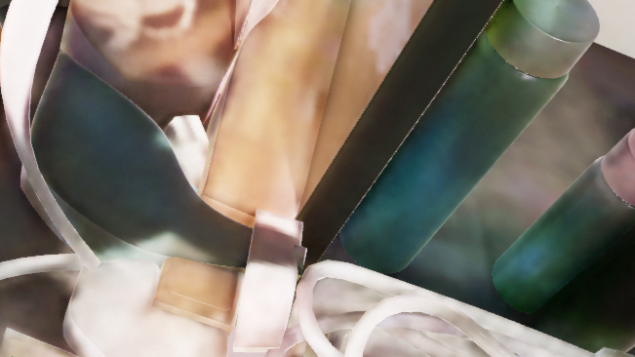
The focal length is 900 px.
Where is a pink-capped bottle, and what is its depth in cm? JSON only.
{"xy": [540, 273], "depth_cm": 35.9}
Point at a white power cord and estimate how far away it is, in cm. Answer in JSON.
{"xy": [490, 333], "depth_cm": 31.3}
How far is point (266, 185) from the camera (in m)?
0.327
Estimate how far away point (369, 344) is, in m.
0.308
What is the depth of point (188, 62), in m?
0.366
